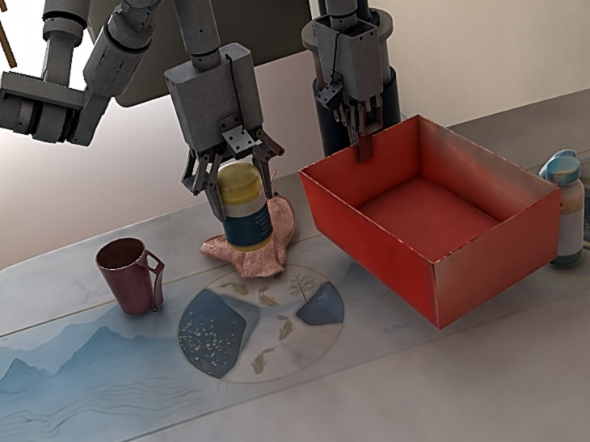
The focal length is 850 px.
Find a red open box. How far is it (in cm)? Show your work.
Position in the image: (480, 218)
Edges: (375, 277), (482, 147)
Size in the image = sqrt((482 - 375)**2 + (277 - 147)**2) = 168 px
Actual size ~ 23.2 cm
Distance = focal length * actual size / size in the image = 850 * 23.2 / 168 = 117.4 cm
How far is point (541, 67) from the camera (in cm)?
189.8
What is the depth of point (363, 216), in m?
1.08
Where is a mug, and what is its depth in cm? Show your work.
Position in the image: (120, 263)
Edges: (116, 239), (156, 311)
Size in the image = sqrt((156 - 116)**2 + (311 - 239)**2) = 82 px
Actual size ~ 12.5 cm
Distance = focal length * actual size / size in the image = 850 * 12.5 / 82 = 129.6 cm
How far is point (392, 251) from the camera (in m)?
1.06
